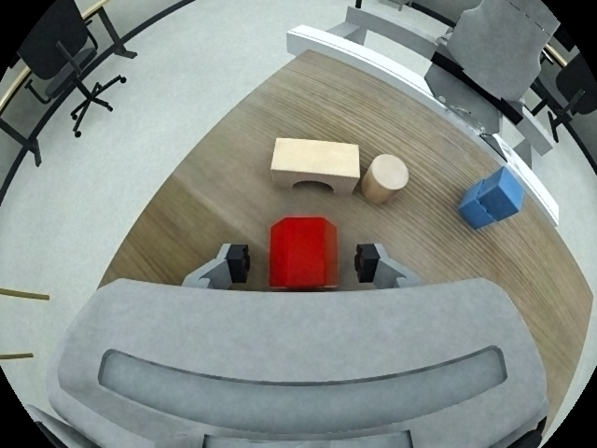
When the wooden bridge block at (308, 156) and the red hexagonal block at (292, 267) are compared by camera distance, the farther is the wooden bridge block.
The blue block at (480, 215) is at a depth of 15 centimetres.
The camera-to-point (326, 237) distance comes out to 13 centimetres.
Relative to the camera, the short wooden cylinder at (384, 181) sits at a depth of 15 centimetres.
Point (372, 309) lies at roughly 8 centimetres from the camera.
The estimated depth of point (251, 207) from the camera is 17 centimetres.
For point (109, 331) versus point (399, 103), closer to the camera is point (109, 331).
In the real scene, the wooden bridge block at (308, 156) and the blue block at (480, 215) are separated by 15 centimetres, point to point.
